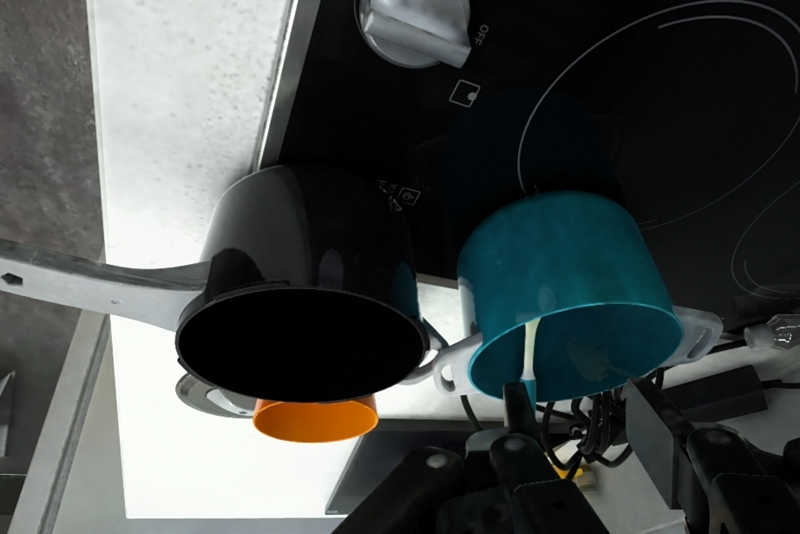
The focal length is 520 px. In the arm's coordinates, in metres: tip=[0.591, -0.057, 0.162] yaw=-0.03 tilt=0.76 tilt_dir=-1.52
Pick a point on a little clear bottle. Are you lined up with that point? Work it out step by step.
Little clear bottle: at (799, 327)
Going straight down, the gripper lands at: (502, 128)
Offset right in the picture ~ 0.235 m
Offset up in the picture ~ -0.213 m
Picture right, in the arm's axes = (cos(yaw), sin(yaw)) = (cos(-0.03), sin(-0.03)) = (1.000, -0.030)
Picture up, in the arm's axes = (-sin(yaw), cos(yaw)) = (0.030, 1.000)
Move = offset right * picture right + offset up * picture up = 0.235 * (1.000, -0.030) + (-0.213) * (0.030, 1.000) = (0.229, -0.220) m
New position = tip + move = (0.591, -0.057) + (0.229, -0.220) = (0.820, -0.277) m
Distance to move = sqrt(0.229**2 + (-0.220)**2) = 0.318 m
Lined up (within 0.02 m)? 0.318 >= 0.02, so no
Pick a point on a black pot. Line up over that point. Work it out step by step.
Black pot: at (340, 305)
Going straight down, the gripper lands at: (502, 128)
Offset right in the picture ~ -0.102 m
Offset up in the picture ~ -0.105 m
Picture right, in the arm's axes = (cos(yaw), sin(yaw)) = (cos(-0.03), sin(-0.03)) = (1.000, -0.030)
Picture up, in the arm's axes = (-sin(yaw), cos(yaw)) = (0.030, 1.000)
Move = offset right * picture right + offset up * picture up = -0.102 * (1.000, -0.030) + (-0.105) * (0.030, 1.000) = (-0.105, -0.102) m
New position = tip + move = (0.591, -0.057) + (-0.105, -0.102) = (0.486, -0.159) m
Distance to move = sqrt((-0.105)**2 + (-0.102)**2) = 0.146 m
Already lined up (within 0.02 m)? 0.146 >= 0.02, so no
